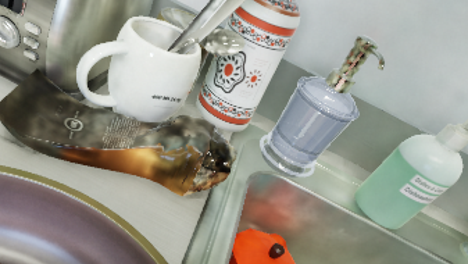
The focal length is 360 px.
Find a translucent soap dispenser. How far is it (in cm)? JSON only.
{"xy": [314, 103], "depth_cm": 43.2}
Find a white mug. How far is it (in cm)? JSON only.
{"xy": [154, 92], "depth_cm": 39.8}
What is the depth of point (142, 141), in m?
0.38
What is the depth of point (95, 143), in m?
0.37
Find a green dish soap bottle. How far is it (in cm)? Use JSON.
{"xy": [420, 170], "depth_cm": 45.1}
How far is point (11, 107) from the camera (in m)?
0.34
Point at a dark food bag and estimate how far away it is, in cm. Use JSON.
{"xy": [189, 142], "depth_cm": 38.0}
